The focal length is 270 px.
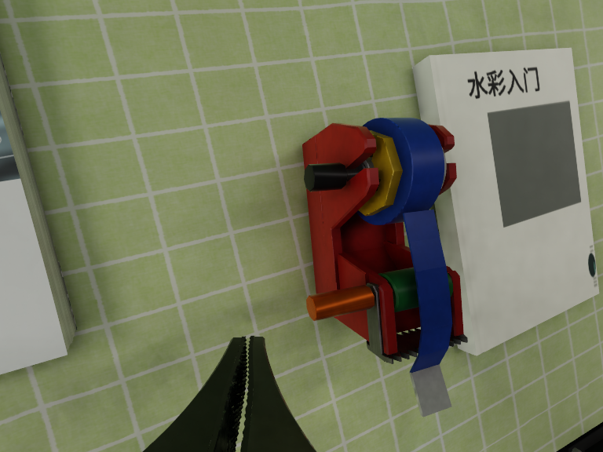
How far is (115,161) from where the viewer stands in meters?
0.165

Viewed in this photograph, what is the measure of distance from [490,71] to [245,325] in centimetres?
30.4

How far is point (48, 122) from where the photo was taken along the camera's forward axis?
0.494 ft

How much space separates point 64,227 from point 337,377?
0.230m

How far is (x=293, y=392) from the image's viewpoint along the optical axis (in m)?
0.216

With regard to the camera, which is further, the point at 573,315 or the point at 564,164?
the point at 573,315

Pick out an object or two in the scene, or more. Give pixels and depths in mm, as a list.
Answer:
- roll (425, 184): 145 mm
- pin (355, 294): 146 mm
- cutter (403, 341): 164 mm

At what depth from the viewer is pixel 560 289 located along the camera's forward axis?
309 mm

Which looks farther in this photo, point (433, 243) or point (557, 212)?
point (557, 212)

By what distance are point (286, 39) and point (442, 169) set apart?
0.506 ft

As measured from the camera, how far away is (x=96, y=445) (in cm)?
16.4

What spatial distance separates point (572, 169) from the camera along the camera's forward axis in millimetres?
313

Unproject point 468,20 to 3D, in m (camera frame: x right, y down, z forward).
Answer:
(0.152, -0.193, 0.276)

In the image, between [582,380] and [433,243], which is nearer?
[433,243]

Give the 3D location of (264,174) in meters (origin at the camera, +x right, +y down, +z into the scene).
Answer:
(-0.030, -0.039, 0.204)

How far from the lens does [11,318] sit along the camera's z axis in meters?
0.130

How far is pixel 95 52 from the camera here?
160 millimetres

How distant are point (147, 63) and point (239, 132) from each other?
0.243ft
